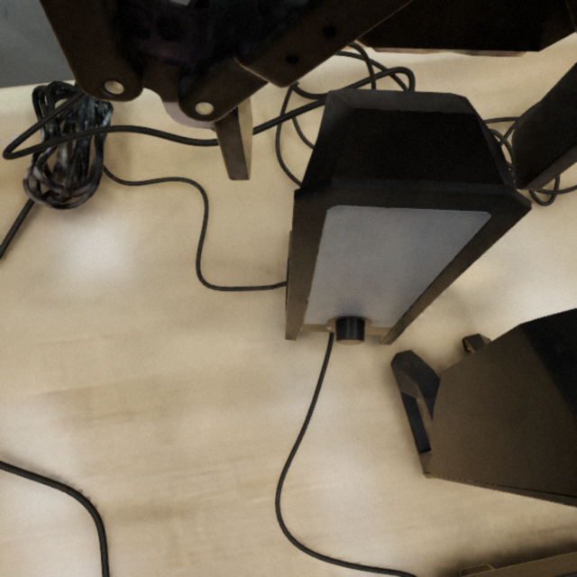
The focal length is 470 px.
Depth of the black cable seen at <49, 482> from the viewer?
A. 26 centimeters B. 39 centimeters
A.
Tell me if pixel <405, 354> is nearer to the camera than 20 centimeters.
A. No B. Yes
A.
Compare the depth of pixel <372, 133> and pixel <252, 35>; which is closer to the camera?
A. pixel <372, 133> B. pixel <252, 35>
B.
